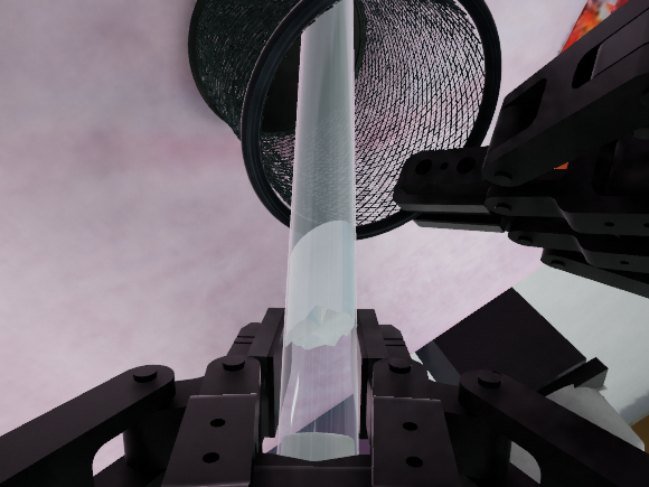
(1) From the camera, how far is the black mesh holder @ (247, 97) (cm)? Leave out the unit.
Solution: 13.7
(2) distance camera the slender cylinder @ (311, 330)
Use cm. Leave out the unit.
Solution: 12.9
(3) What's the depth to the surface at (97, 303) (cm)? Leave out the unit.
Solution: 27.3
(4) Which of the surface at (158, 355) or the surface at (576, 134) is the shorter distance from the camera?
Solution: surface at (576, 134)
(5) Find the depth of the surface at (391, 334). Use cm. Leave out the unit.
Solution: 14.3
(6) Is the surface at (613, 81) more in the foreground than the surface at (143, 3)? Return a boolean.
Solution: True
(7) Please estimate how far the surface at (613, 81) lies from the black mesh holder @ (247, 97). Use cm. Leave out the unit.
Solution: 8.7
